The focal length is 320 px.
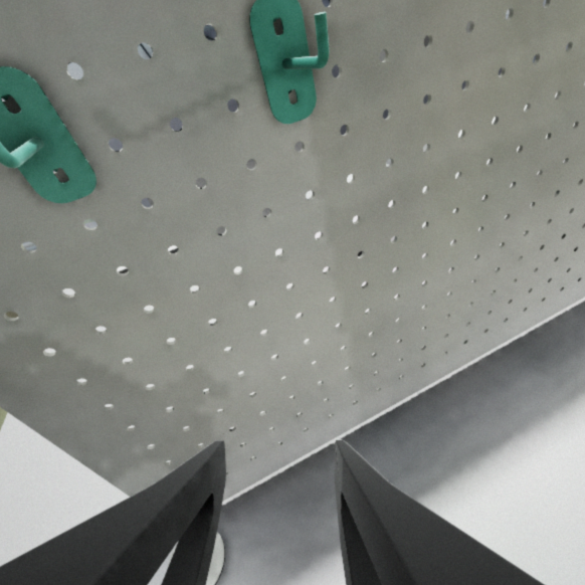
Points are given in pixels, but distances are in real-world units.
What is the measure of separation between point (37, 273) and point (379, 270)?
7.60 inches

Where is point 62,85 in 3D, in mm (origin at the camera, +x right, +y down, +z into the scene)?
(-83, -75, 118)

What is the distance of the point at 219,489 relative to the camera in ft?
0.312

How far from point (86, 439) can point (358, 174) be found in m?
0.231

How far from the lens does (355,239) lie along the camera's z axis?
0.205 metres

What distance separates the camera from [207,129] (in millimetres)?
142

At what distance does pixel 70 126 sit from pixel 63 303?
0.080 meters

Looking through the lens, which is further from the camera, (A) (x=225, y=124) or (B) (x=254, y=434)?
(B) (x=254, y=434)

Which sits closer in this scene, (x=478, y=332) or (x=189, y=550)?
(x=189, y=550)

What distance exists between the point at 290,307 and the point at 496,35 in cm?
18.8

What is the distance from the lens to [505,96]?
0.192 m

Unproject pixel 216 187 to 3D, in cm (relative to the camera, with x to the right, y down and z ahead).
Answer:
(-3.6, -5.1, 15.6)

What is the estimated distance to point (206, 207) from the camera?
0.523 ft

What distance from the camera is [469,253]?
25.5 centimetres

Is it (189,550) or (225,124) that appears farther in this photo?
(225,124)

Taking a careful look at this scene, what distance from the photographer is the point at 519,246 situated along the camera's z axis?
10.86 inches

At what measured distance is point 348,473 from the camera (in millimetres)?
77
